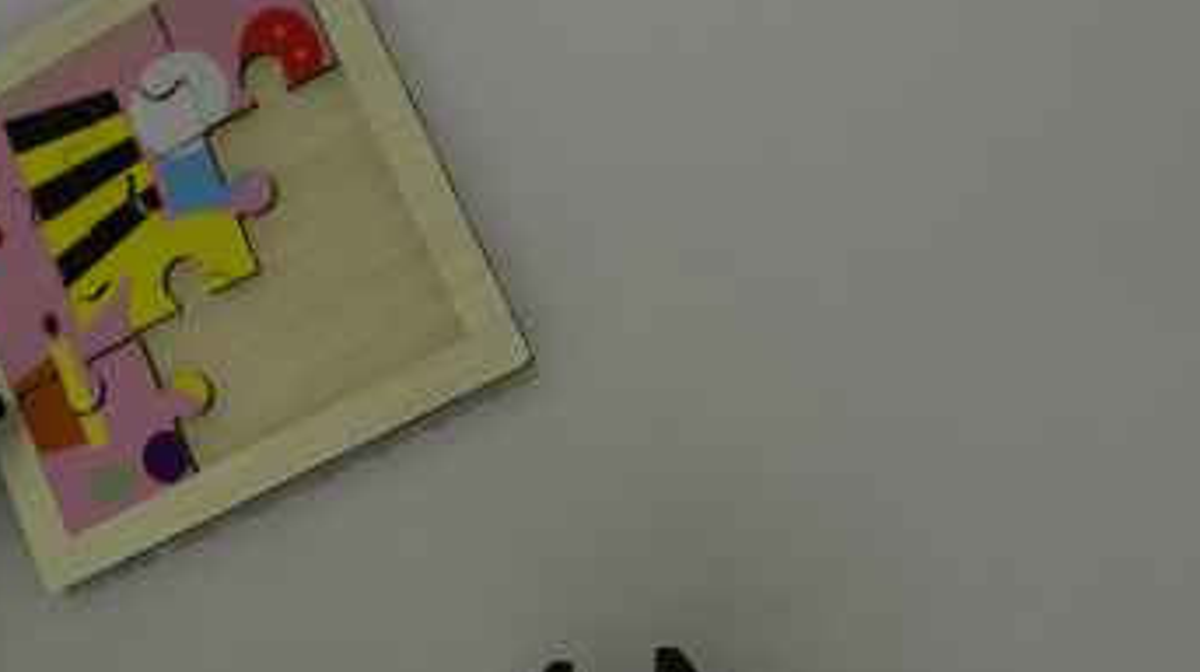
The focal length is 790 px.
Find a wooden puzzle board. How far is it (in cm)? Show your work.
Location: (365, 264)
Edges: (69, 9), (295, 478)
Span in pixels = √((295 − 69)² + (478 − 9)²) = 521 px
Physical span ≈ 10.8 cm
Distance = focal length × physical span ÷ span in pixels = 790 × 10.8 ÷ 521 = 16.4 cm
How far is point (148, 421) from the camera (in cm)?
15.4
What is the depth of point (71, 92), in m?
0.160
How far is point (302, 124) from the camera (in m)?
0.155
